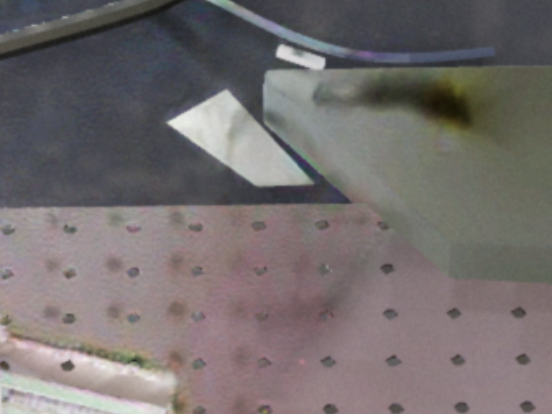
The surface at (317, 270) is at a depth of 1.5 meters.
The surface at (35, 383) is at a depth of 1.4 meters.
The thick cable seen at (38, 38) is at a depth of 1.5 meters.
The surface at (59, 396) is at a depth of 1.4 meters.
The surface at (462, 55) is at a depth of 1.6 meters.
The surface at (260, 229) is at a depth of 1.5 meters.
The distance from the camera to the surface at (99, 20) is 1.6 meters.
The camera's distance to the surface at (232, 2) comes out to 1.6 meters.
